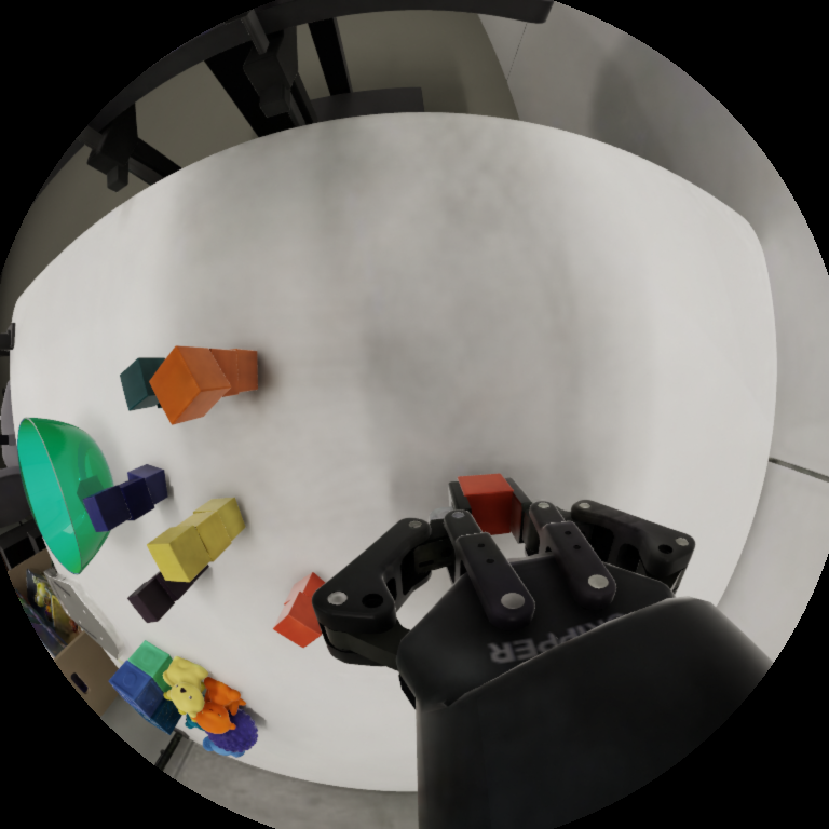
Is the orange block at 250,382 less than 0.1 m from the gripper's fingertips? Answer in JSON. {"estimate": false}
